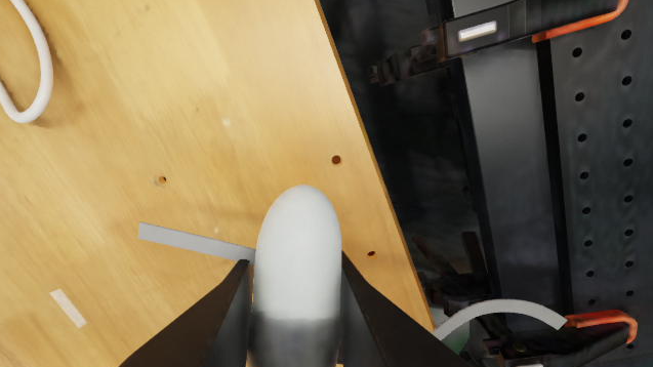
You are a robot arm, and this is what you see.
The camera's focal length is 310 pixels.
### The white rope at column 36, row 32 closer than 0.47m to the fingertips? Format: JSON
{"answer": true}

